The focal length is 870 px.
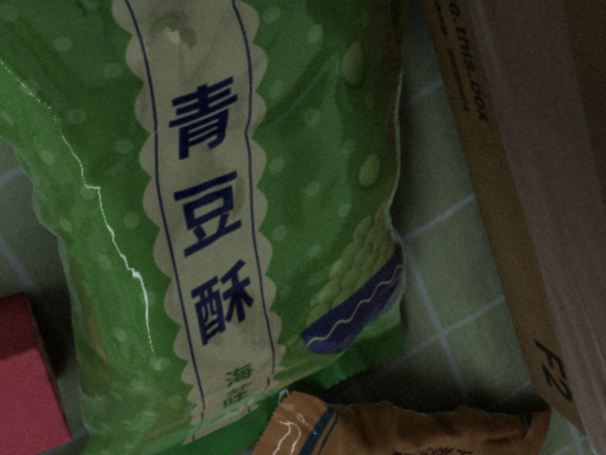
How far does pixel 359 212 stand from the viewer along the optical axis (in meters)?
0.231

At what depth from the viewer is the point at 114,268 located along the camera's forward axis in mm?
204

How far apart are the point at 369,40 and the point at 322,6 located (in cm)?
1.9

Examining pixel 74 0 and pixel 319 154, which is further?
pixel 319 154

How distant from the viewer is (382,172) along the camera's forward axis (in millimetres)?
230

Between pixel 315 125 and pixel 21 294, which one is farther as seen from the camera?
pixel 21 294

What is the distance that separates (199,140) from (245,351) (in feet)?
0.218

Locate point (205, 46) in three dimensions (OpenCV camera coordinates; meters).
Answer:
(-0.022, -0.040, 0.192)

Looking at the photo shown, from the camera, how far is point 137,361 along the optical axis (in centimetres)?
21.7

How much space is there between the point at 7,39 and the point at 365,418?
19.2 centimetres

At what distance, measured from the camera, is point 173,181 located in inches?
7.77

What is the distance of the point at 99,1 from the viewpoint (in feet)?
0.626

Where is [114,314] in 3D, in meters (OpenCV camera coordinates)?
(-0.047, 0.021, 0.211)

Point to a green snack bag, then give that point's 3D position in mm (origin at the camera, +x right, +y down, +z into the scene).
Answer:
(150, 135), at (-34, -21, 193)

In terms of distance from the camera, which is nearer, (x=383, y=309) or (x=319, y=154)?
(x=319, y=154)

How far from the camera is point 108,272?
0.205 metres

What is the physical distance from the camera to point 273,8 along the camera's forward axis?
0.195m

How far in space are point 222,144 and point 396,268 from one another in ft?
0.301
